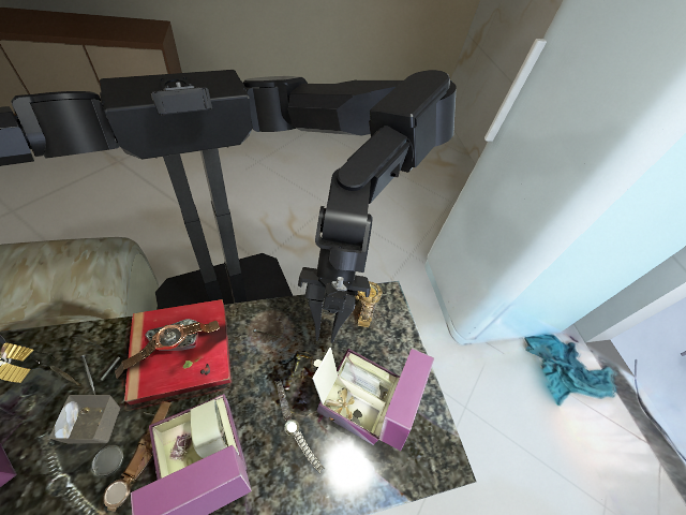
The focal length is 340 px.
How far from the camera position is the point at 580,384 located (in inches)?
73.32

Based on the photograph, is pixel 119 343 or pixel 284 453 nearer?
pixel 284 453

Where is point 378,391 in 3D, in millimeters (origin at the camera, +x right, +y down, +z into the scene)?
(65, 242, 619)

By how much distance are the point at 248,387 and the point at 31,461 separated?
31.3cm

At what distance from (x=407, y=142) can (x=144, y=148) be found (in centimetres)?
52.6

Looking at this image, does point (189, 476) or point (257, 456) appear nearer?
point (189, 476)

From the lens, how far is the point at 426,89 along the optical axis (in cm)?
56.7

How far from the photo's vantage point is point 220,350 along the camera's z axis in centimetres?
61.2

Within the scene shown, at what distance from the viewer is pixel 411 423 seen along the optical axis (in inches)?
17.58

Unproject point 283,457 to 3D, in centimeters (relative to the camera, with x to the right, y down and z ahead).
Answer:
(-9.5, 31.8, 54.4)

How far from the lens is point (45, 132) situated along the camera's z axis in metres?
0.603

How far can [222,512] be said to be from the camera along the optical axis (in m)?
0.492

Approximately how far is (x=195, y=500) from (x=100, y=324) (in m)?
0.413

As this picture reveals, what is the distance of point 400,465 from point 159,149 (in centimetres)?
74.9

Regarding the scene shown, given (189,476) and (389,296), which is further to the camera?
(389,296)

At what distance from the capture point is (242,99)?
0.700 meters

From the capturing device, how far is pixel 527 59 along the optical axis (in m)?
1.233

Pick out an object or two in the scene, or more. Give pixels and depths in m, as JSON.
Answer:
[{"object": "clear plastic case", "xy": [77, 409], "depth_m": 0.536}, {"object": "purple watch box", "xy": [193, 494], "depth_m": 0.374}, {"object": "rose gold link watch", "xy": [163, 336], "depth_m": 0.587}, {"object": "teal cloth", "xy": [556, 348], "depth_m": 1.995}, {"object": "red flat box", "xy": [182, 376], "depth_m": 0.577}]
